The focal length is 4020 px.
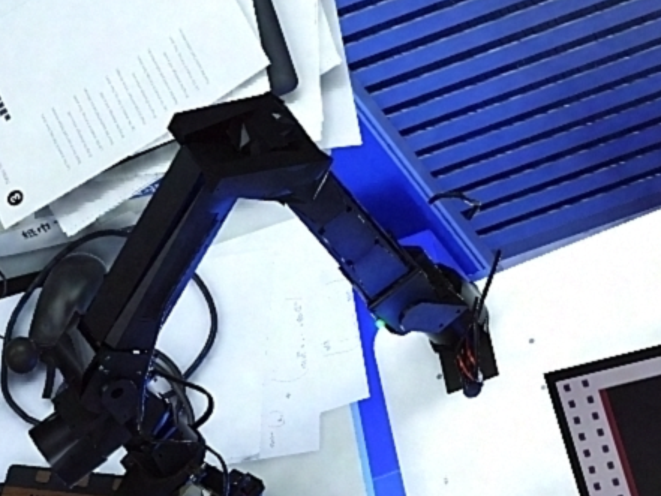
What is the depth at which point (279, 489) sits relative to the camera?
3692 millimetres

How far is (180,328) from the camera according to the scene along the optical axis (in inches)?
149.91

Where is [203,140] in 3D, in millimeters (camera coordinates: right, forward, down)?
(-107, 3363, -90)

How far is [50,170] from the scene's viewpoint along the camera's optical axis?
381.0 centimetres

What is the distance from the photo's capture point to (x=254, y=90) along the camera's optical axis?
3776mm

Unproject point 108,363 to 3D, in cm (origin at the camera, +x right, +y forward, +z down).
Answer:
(-18.8, 341.0, 9.8)

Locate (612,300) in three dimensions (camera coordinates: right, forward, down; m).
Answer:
(0.254, 3.632, 0.047)

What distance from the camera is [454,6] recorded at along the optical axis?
13.616 feet

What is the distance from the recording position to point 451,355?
3.674 m

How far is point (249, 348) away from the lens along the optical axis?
3.769 metres

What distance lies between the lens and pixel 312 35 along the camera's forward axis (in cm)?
382.6

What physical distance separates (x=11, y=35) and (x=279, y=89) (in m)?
0.287

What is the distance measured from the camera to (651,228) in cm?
364.7
